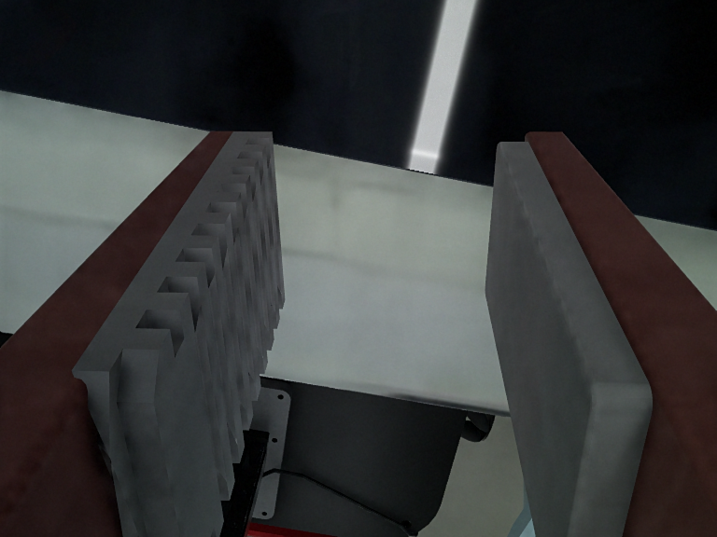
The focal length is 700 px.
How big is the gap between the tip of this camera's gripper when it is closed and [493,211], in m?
0.01

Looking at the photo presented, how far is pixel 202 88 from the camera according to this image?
12.7 cm

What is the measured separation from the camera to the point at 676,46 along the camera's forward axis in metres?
0.12

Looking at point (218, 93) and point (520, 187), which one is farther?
point (218, 93)

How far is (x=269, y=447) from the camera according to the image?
775 millimetres

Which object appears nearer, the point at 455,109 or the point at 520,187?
the point at 520,187

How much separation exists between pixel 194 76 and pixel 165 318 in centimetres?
9.5

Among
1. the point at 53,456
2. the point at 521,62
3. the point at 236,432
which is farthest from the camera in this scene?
the point at 521,62

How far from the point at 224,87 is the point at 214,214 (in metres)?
0.08

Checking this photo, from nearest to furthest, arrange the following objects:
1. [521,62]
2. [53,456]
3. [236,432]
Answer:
[53,456]
[236,432]
[521,62]

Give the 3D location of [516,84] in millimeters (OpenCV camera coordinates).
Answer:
(28, -33, 124)

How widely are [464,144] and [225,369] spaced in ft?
0.29

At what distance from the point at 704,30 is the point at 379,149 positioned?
59 millimetres

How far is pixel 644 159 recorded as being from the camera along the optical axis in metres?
0.13

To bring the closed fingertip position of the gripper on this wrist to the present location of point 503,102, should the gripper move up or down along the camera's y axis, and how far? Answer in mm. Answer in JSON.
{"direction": "up", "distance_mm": 25}

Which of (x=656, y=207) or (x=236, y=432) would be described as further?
(x=656, y=207)

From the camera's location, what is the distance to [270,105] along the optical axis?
12.8cm

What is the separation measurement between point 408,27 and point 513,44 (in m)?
0.02

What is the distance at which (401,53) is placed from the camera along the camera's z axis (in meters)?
0.12

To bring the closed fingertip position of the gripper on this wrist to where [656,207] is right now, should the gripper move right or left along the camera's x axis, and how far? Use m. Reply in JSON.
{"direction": "right", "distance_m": 0.054}

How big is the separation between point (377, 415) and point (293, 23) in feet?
2.22

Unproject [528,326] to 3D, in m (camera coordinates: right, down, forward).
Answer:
(0.013, 0.004, 0.053)

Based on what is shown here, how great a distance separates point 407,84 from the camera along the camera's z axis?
0.12 metres

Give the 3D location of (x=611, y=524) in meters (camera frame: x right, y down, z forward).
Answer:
(0.014, 0.014, 0.039)

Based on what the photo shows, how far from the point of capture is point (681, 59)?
0.12 m

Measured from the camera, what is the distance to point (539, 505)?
0.158ft

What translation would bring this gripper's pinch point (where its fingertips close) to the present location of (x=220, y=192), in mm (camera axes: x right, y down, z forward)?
(-14, -1, -19)
